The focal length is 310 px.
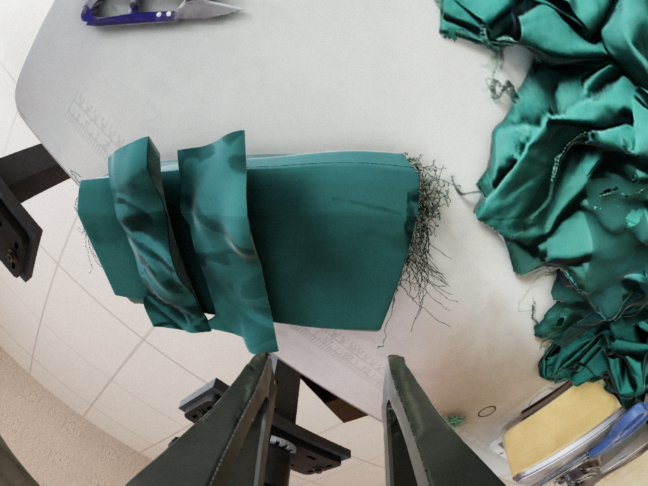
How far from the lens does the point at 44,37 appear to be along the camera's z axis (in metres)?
0.133

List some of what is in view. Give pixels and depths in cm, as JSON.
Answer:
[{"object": "folded green fabric", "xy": [335, 272], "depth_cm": 15.3}, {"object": "thread snips", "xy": [190, 7], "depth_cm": 13.5}]

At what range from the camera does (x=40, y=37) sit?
133mm

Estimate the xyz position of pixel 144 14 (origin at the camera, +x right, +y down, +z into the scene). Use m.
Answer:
(-0.110, -0.140, 0.132)

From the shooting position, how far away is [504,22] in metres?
0.124

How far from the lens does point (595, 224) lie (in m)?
0.150

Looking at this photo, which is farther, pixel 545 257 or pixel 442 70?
pixel 545 257

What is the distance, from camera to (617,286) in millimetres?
159

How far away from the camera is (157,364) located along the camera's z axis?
1.233 meters

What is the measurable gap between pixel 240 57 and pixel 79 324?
158.5cm

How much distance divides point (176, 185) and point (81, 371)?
6.262 feet

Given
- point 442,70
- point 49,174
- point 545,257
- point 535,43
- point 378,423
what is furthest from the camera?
point 378,423

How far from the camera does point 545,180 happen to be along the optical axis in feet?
0.511

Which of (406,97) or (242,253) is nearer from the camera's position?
(242,253)

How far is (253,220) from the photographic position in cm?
14.4

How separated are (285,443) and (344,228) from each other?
0.910 feet

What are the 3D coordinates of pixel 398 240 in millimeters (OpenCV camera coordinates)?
(36, -1, 145)

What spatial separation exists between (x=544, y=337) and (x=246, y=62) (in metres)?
0.333
